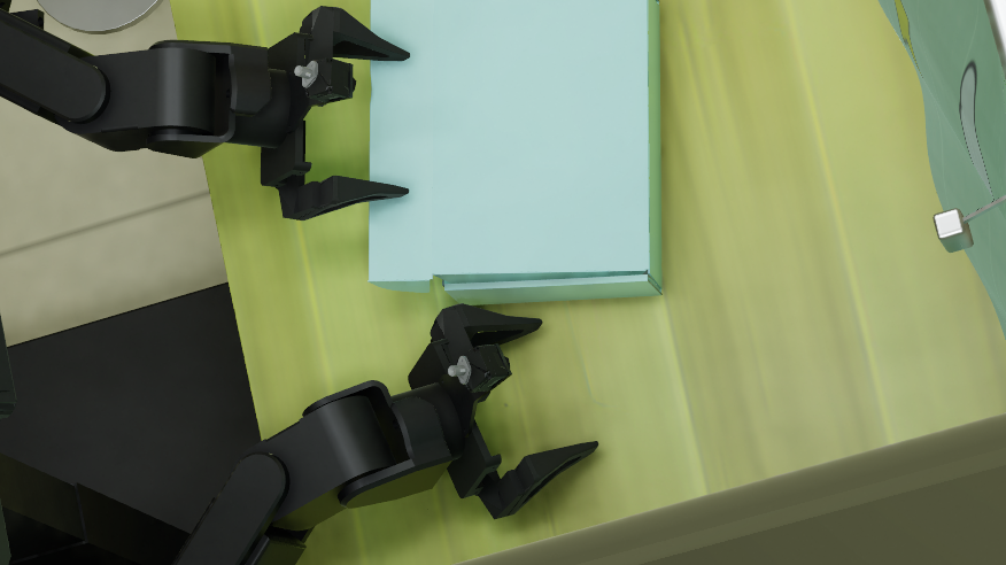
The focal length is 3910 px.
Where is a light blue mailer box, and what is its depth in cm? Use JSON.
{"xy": [543, 115], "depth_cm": 286.5}
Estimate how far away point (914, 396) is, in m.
2.802
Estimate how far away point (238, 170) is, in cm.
298.8
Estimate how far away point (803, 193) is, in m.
2.862
